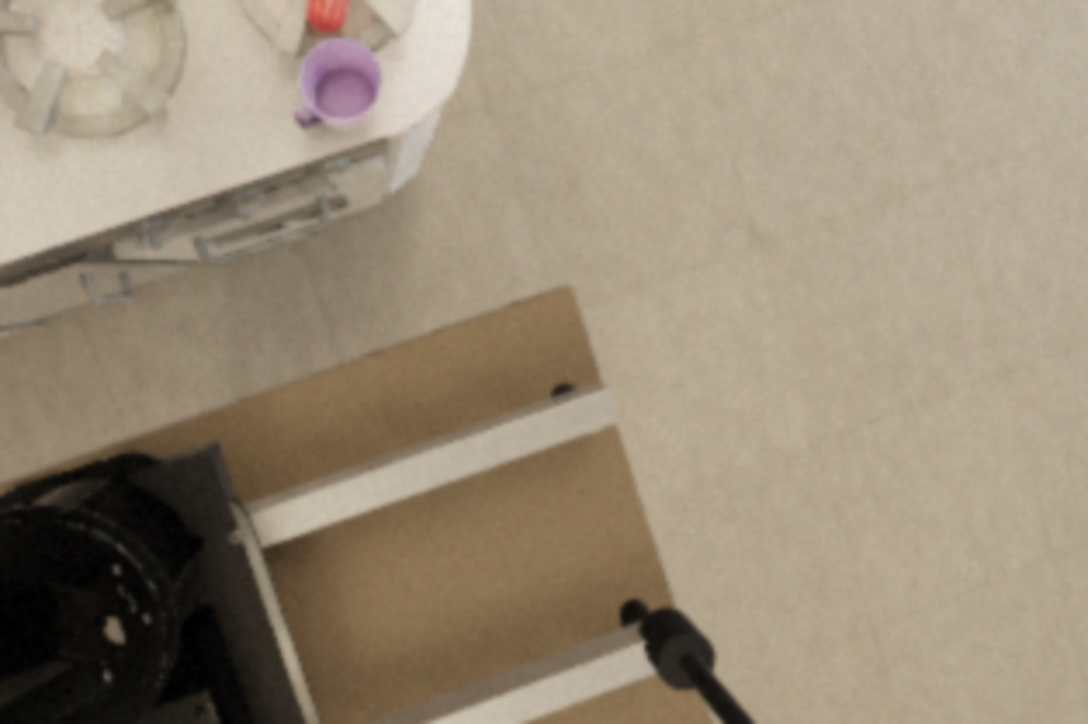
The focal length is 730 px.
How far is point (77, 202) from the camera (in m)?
0.49
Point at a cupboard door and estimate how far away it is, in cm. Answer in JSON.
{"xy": [88, 278], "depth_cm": 61.8}
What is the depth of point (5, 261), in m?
0.49
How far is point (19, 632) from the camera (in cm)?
22.0
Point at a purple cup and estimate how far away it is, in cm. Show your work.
Location: (341, 84)
Endpoints: (337, 38), (337, 127)
Size in the image = 127 - 38 = 89 px
Physical size ≈ 5.8 cm
Distance = focal length · physical size / size in the image = 730 · 5.8 / 89 = 47.6 cm
